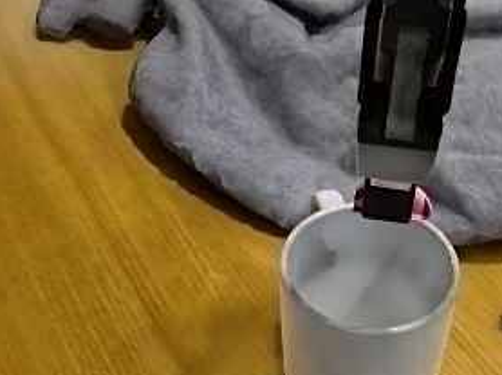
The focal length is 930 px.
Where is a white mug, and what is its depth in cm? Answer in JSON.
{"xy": [365, 298], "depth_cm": 54.3}
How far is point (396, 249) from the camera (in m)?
0.508
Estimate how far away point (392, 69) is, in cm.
31.7
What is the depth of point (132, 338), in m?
0.595
